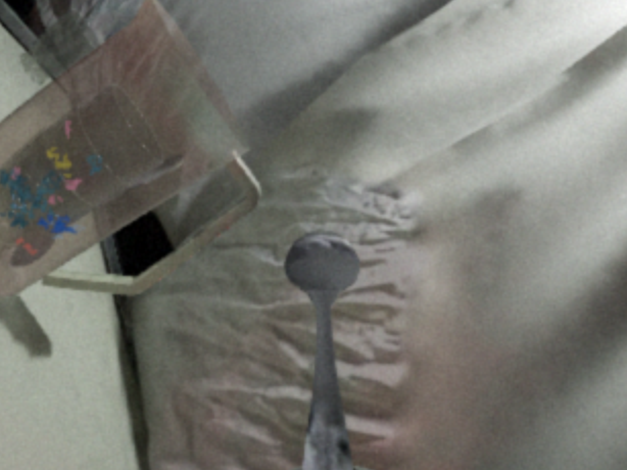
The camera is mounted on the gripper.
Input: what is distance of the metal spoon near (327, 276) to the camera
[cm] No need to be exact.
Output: Maybe 30 centimeters.
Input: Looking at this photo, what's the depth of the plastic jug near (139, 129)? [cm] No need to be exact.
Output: The depth is 39 centimeters.
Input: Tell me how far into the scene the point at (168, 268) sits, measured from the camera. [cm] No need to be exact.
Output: 48 centimeters from the camera.
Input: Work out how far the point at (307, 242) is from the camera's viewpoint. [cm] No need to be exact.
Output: I'd say 33 centimeters.
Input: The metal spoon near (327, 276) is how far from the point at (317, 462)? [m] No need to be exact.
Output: That's roughly 0.11 meters.
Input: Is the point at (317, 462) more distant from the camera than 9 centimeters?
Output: yes
